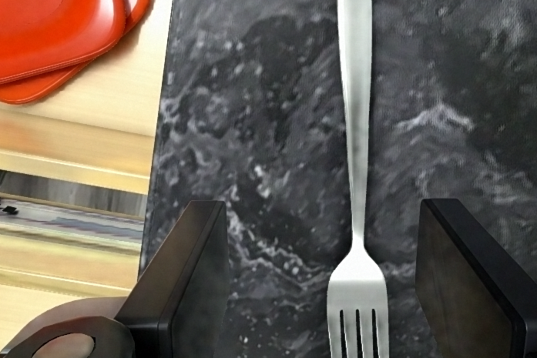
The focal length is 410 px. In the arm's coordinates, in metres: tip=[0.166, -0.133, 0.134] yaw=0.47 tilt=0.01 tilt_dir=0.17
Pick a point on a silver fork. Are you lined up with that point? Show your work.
Silver fork: at (347, 285)
Where the gripper would land: (308, 142)
Gap right in the image ≈ 0.017 m
Gap up in the image ≈ -0.064 m
Image right, in the arm's axes = (cos(yaw), sin(yaw)) = (cos(0.47), sin(0.47)) = (0.892, 0.453)
Image up, in the arm's axes = (-sin(yaw), cos(yaw)) = (-0.453, 0.892)
Move = gap right × image right + gap up × image up = 0.017 × (0.892, 0.453) + (-0.064) × (-0.453, 0.892) = (0.044, -0.049) m
New position = tip + move = (0.166, -0.133) + (0.044, -0.049) = (0.210, -0.182) m
Distance to move = √(0.044² + (-0.049)²) = 0.066 m
Lined up (within 0.02 m)? 0.066 ≥ 0.02, so no
